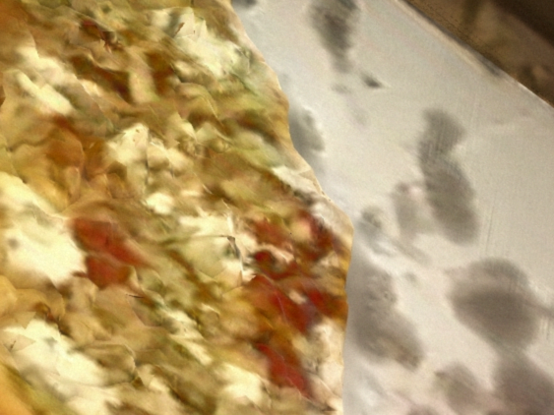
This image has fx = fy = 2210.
Input: Point (x=47, y=279) — depth? A rough figure will do.
Output: 29 inches
Input: Is it the case that point (x=7, y=46) is closer to the camera than point (x=486, y=32)? Yes or no?
Output: Yes
Input: Quick one: depth of point (x=15, y=302)? A rough figure will do.
Output: 28 inches
